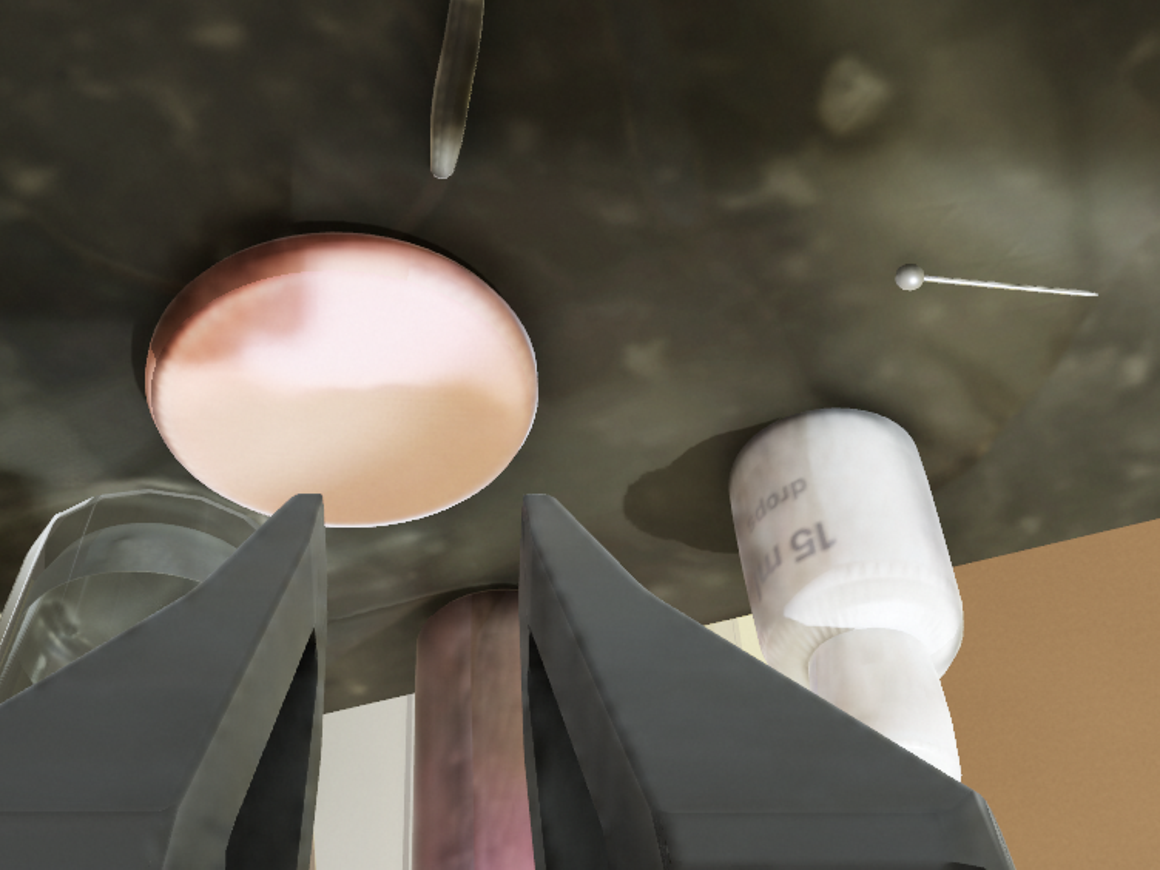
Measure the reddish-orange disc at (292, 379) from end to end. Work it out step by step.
Physical size ≈ 5.7 cm
Endpoints: (145, 379), (536, 379)
Size in pixels = 536 − 145 = 391 px
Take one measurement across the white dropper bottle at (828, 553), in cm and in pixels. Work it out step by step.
Physical size ≈ 3.0 cm
Endpoints: (743, 572), (942, 529)
Size in pixels = √((942 − 743)² + (572 − 529)²) = 204 px
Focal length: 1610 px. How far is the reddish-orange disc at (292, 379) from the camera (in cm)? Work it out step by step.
Distance = focal length × physical size ÷ size in pixels = 1610 × 5.7 ÷ 391 = 23.5 cm
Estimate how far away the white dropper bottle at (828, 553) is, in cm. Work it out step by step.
Distance = focal length × physical size ÷ size in pixels = 1610 × 3.0 ÷ 204 = 23.7 cm
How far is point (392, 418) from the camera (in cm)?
23.7
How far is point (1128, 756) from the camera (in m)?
1.189
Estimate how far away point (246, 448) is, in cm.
24.2
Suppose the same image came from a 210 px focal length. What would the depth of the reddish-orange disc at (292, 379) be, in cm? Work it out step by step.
Distance = focal length × physical size ÷ size in pixels = 210 × 5.7 ÷ 391 = 3.1 cm
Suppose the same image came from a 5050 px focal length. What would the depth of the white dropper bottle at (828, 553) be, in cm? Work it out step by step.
Distance = focal length × physical size ÷ size in pixels = 5050 × 3.0 ÷ 204 = 74.3 cm
